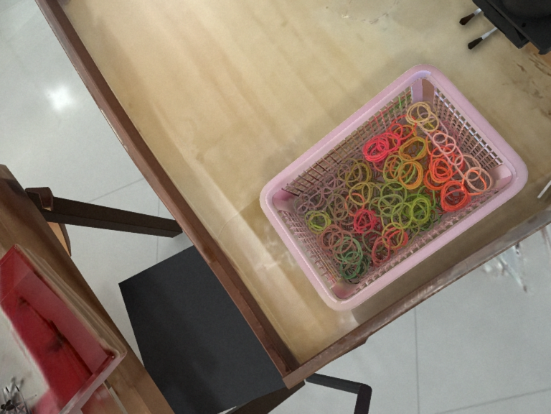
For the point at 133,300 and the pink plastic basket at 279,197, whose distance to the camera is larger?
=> The point at 133,300.
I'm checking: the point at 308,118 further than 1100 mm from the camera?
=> No.
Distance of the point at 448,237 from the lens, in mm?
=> About 472 mm.
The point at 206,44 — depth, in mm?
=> About 675 mm.
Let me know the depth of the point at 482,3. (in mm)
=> About 467 mm.
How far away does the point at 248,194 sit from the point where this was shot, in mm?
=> About 624 mm.
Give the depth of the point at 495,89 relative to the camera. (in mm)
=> About 539 mm.
